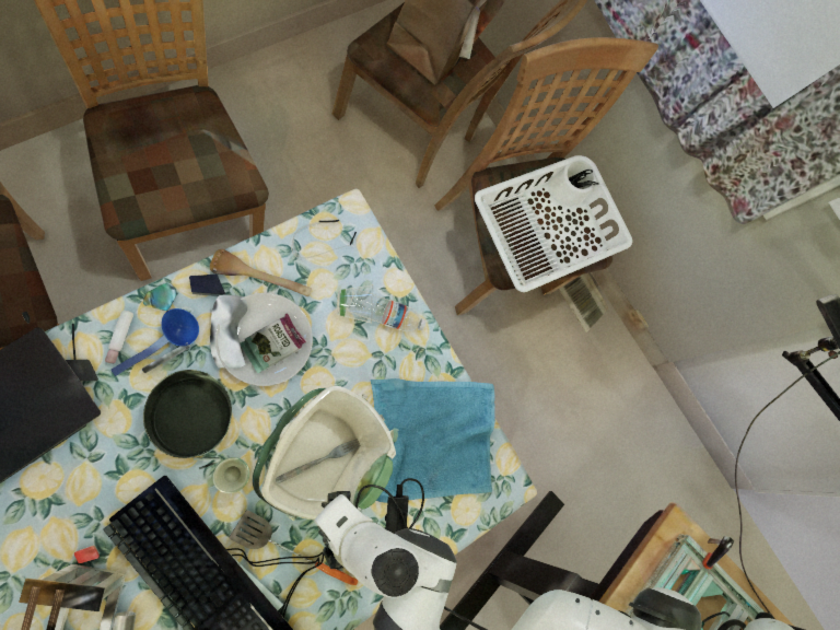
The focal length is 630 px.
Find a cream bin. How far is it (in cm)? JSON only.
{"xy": [327, 411], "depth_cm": 148.9}
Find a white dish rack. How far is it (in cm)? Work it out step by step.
Location: (483, 199)
Edges: (532, 171), (575, 271)
Span in pixels = √((575 - 532)² + (271 - 171)²) = 109 px
True span ≈ 34.8 cm
Depth = focal length · true span / span in pixels = 630 · 34.8 / 109 = 201.1 cm
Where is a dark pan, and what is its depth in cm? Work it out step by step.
Location: (173, 406)
Edges: (176, 457), (199, 370)
Span in pixels = √((199 - 176)² + (457 - 370)²) = 90 px
True span ≈ 19.8 cm
Depth = focal length · true span / span in pixels = 630 · 19.8 / 90 = 138.6 cm
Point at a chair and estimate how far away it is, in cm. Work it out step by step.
Location: (163, 177)
Edges: (86, 141), (218, 96)
Span in pixels = √((218 - 86)² + (141 - 96)²) = 139 px
True span ≈ 39.6 cm
Depth = focal length · true span / span in pixels = 630 · 39.6 / 139 = 179.5 cm
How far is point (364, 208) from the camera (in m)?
1.640
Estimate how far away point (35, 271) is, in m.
1.681
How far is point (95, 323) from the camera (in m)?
1.410
